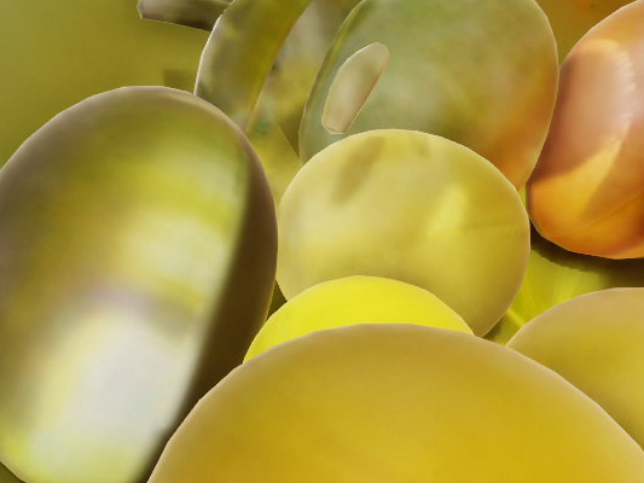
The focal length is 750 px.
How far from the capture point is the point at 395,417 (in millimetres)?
72

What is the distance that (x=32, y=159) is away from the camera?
13.7 centimetres

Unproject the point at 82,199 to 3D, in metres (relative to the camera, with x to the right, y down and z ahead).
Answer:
(-0.040, -0.007, 0.129)

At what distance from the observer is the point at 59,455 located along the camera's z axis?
0.118 meters

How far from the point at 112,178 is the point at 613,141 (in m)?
0.116

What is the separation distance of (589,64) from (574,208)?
0.127ft

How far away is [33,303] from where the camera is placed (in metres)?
0.121

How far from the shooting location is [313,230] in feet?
0.490

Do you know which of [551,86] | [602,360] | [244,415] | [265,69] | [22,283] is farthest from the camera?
[551,86]

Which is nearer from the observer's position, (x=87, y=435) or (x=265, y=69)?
(x=87, y=435)

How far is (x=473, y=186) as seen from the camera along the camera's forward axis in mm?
149

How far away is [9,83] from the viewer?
0.177 metres

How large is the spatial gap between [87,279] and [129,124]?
32 millimetres

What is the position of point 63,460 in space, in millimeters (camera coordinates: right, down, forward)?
(-39, 33, 118)

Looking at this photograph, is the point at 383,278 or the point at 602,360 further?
the point at 383,278

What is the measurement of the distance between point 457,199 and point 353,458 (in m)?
0.085

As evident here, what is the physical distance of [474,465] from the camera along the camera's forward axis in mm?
68
